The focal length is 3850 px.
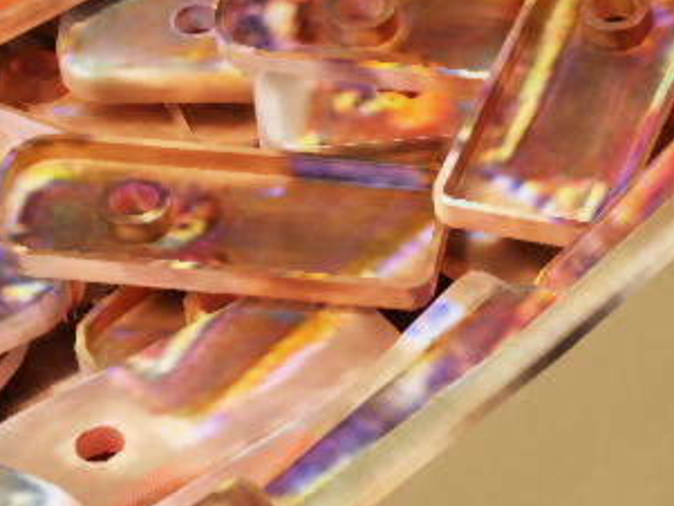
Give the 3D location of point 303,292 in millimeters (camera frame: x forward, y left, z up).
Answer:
(502, 4, -5)

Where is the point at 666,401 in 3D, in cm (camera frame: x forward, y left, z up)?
(46.5, -4.0, -1.8)

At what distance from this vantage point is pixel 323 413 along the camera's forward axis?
48.8 centimetres

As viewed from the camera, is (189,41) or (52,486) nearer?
(52,486)

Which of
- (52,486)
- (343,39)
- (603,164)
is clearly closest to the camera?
(52,486)

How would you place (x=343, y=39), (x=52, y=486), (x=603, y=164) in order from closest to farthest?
(x=52, y=486), (x=603, y=164), (x=343, y=39)

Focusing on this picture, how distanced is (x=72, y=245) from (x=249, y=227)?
0.024 meters

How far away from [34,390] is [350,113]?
0.190 ft

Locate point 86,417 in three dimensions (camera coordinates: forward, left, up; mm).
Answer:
(494, 32, -21)

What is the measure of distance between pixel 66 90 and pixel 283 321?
2.64 inches

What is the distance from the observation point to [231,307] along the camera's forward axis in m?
0.507

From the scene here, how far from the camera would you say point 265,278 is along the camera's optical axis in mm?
501

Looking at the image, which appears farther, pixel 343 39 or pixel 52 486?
pixel 343 39

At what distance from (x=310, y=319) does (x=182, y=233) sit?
0.073 ft

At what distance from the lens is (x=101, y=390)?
1.633 ft

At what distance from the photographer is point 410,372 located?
46.9 centimetres

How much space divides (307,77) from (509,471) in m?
0.106

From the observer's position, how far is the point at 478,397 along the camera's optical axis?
1.418ft

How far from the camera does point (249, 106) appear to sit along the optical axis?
1.797 ft

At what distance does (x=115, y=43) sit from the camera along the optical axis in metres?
0.544

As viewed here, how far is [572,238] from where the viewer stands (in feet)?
1.611

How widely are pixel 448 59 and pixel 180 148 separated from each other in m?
0.041
